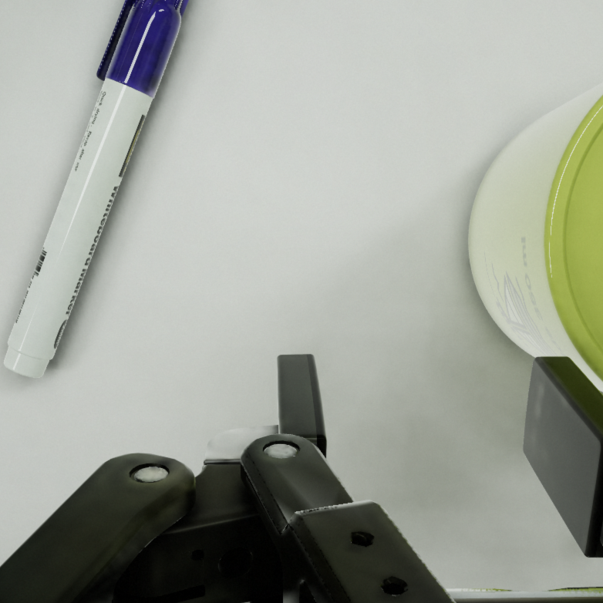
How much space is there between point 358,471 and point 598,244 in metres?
0.127

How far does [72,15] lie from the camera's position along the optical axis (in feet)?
0.897

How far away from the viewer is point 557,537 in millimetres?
279

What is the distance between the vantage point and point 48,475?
28.3 centimetres

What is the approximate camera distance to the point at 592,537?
0.140 metres

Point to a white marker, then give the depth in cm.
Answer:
[123, 120], 26.0 cm

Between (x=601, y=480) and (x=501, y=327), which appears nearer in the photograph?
(x=601, y=480)

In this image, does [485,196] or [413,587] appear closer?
[413,587]

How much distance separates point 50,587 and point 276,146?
0.198 metres

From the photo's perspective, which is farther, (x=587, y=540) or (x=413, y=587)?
(x=587, y=540)

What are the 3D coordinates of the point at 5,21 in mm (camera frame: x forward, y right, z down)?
(274, -93, -87)

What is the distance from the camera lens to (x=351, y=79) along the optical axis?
272 millimetres

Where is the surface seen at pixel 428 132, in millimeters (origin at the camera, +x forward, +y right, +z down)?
(272, 39, -52)

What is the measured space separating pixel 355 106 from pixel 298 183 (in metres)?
0.029

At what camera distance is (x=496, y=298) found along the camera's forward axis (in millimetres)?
244

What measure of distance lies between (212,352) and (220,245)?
1.35 inches

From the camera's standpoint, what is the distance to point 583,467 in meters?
0.142

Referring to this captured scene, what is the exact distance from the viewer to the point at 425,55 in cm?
27.1
